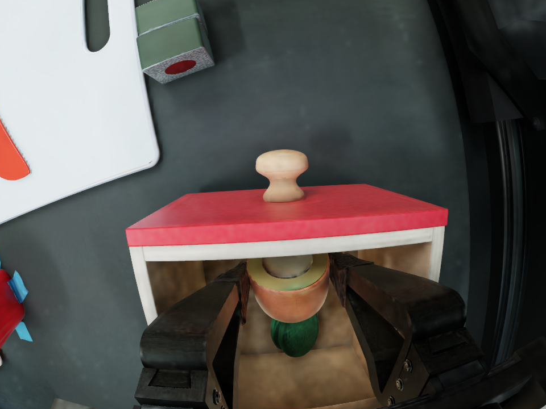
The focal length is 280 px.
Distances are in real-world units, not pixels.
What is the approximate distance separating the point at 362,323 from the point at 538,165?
0.255m

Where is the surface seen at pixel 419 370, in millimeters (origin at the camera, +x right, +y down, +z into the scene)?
(39, 44, 60)

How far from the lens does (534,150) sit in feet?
0.613

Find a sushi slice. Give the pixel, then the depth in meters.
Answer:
[177, 4], 0.126 meters

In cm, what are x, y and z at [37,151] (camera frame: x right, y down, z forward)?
(-18.4, -4.1, 16.5)

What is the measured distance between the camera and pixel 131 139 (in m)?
0.168

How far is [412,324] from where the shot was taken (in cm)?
6.6

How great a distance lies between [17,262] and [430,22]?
41.1 centimetres

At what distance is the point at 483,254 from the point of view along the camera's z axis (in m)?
0.201

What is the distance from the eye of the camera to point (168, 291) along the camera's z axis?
0.107 m

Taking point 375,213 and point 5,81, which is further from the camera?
point 5,81

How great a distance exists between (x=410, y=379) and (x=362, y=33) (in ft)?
0.655

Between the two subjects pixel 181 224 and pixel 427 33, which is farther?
pixel 427 33

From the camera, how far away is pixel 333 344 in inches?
7.54

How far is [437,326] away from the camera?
2.57 inches

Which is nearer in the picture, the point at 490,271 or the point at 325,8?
the point at 325,8

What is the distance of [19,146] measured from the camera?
0.163 metres

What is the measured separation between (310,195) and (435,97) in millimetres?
132
